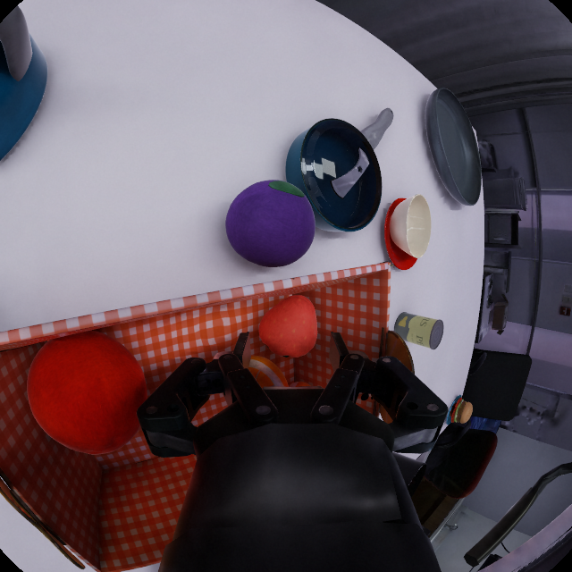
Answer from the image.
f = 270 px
Q: How far does the strawberry at pixel x=297, y=333 lie from the point of view of this shot?
A: around 192 mm
Q: How far does the purple toy at pixel x=280, y=222 lie from the point of view of this shot?
A: around 168 mm
Q: How far does the small can at pixel x=419, y=327 lie from the point of view of this shot?
A: around 330 mm
Q: How far does the red plush fruit at pixel x=71, y=407 lie from the point of view of this shot?
A: around 90 mm
Q: How far does the small teal pan at pixel x=294, y=154 lie from the point of view of this shot?
A: around 214 mm
